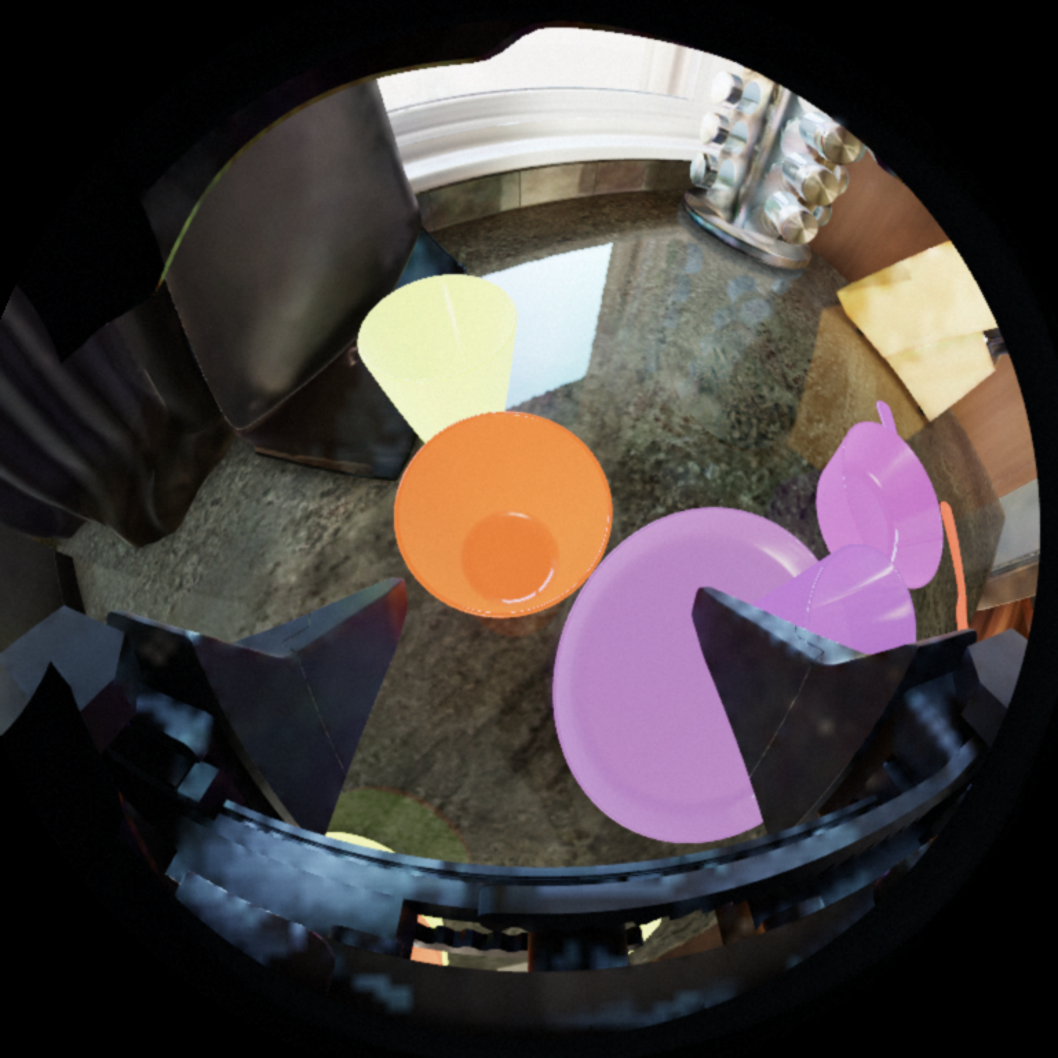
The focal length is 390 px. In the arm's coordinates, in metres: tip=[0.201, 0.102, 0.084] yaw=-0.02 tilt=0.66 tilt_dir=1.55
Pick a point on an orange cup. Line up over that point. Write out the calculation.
Orange cup: at (467, 528)
Where the gripper would land: (540, 624)
Error right in the image ~ -0.041 m
Error up in the image ~ 0.048 m
Image right, in the arm's axes = (cos(yaw), sin(yaw)) = (cos(-0.02), sin(-0.02)) = (1.000, -0.020)
Image up, in the arm's axes = (-sin(yaw), cos(yaw)) = (0.020, 1.000)
Move = error right * image right + error up * image up = -0.041 * (1.000, -0.020) + 0.048 * (0.020, 1.000) = (-0.040, 0.049) m
New position = tip + move = (0.201, 0.102) + (-0.040, 0.049) = (0.161, 0.151) m
Length of the move = sqrt((-0.040)**2 + 0.049**2) = 0.063 m
Lined up to begin with (within 0.02 m)? 0.063 >= 0.02, so no
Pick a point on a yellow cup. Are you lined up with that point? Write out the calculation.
Yellow cup: at (438, 336)
Where the gripper would land: (540, 624)
Error right in the image ~ -0.065 m
Error up in the image ~ 0.156 m
Image right, in the arm's axes = (cos(yaw), sin(yaw)) = (cos(-0.02), sin(-0.02)) = (1.000, -0.020)
Image up, in the arm's axes = (-sin(yaw), cos(yaw)) = (0.020, 1.000)
Move = error right * image right + error up * image up = -0.065 * (1.000, -0.020) + 0.156 * (0.020, 1.000) = (-0.062, 0.157) m
New position = tip + move = (0.201, 0.102) + (-0.062, 0.157) = (0.139, 0.259) m
Length of the move = sqrt((-0.062)**2 + 0.157**2) = 0.169 m
Lined up (within 0.02 m)? 0.169 >= 0.02, so no
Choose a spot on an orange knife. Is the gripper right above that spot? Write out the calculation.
Orange knife: at (956, 553)
Where the gripper would land: (540, 624)
Error right in the image ~ 0.398 m
Error up in the image ~ 0.041 m
Image right, in the arm's axes = (cos(yaw), sin(yaw)) = (cos(-0.02), sin(-0.02)) = (1.000, -0.020)
Image up, in the arm's axes = (-sin(yaw), cos(yaw)) = (0.020, 1.000)
Move = error right * image right + error up * image up = 0.398 * (1.000, -0.020) + 0.041 * (0.020, 1.000) = (0.399, 0.033) m
New position = tip + move = (0.201, 0.102) + (0.399, 0.033) = (0.600, 0.135) m
Length of the move = sqrt(0.399**2 + 0.033**2) = 0.400 m
Lined up (within 0.02 m)? 0.400 >= 0.02, so no
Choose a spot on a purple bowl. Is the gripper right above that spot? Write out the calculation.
Purple bowl: at (864, 473)
Where the gripper would land: (540, 624)
Error right in the image ~ 0.259 m
Error up in the image ~ 0.107 m
Image right, in the arm's axes = (cos(yaw), sin(yaw)) = (cos(-0.02), sin(-0.02)) = (1.000, -0.020)
Image up, in the arm's axes = (-sin(yaw), cos(yaw)) = (0.020, 1.000)
Move = error right * image right + error up * image up = 0.259 * (1.000, -0.020) + 0.107 * (0.020, 1.000) = (0.261, 0.102) m
New position = tip + move = (0.201, 0.102) + (0.261, 0.102) = (0.462, 0.204) m
Length of the move = sqrt(0.261**2 + 0.102**2) = 0.280 m
Lined up (within 0.02 m)? 0.280 >= 0.02, so no
